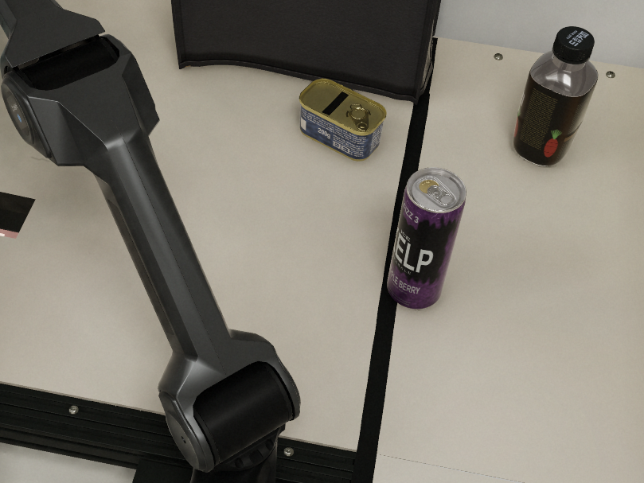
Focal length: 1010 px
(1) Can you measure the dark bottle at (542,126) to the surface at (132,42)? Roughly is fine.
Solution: 0.52 m
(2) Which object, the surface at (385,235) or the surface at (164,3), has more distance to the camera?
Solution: the surface at (164,3)
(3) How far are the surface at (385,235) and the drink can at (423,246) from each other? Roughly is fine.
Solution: 0.14 m
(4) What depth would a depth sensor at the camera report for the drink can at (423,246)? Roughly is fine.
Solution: 0.94 m
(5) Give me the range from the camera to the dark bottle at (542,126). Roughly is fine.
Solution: 1.11 m
